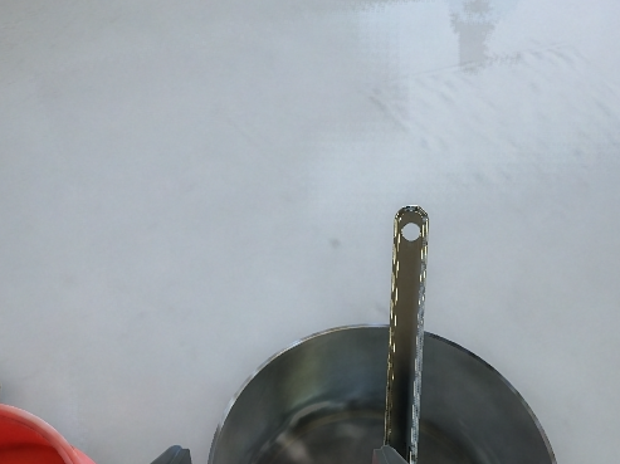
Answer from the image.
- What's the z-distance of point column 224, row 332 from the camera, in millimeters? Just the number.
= 258
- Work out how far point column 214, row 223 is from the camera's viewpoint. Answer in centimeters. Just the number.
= 29.1
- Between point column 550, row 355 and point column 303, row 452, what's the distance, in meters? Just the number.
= 0.092
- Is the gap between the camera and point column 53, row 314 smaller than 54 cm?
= yes
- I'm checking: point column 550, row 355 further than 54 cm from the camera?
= no
